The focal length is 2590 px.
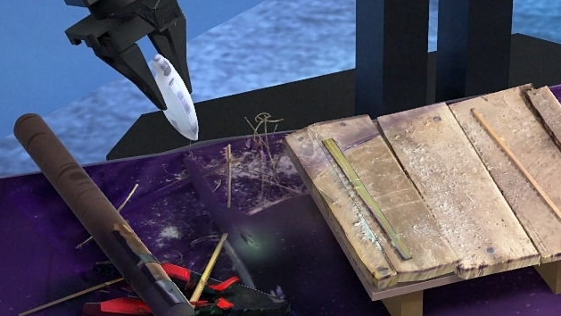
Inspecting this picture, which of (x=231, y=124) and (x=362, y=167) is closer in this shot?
(x=362, y=167)

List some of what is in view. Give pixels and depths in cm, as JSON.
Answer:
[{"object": "red handled pliers", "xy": [234, 295], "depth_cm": 225.5}, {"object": "flat bamboo strip", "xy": [376, 213], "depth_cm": 223.3}, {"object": "low wooden platform", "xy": [430, 179], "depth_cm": 227.8}, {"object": "thin tan wooden stick", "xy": [551, 203], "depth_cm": 225.4}, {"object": "white plastic bottle", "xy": [178, 91], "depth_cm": 229.2}]

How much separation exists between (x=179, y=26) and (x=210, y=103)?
2.618 ft

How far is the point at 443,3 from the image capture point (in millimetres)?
2744

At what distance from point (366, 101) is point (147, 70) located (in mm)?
534

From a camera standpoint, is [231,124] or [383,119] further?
[231,124]

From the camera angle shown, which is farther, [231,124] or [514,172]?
[231,124]

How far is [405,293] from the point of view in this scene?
86.21 inches

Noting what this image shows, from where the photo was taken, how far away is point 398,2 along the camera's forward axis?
2.637 metres

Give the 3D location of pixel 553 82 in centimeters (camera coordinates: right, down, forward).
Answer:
(32.6, -9.0, 309.2)

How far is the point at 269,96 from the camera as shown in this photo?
3076 millimetres

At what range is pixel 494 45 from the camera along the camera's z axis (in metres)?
2.715

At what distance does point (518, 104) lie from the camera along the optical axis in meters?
2.371

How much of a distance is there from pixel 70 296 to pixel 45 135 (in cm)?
20.3

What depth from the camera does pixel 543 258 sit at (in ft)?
7.232

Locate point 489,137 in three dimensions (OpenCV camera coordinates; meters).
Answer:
(0.188, -0.018, 2.332)

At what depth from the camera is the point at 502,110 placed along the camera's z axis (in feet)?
7.758

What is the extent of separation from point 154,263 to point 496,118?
1.149 ft
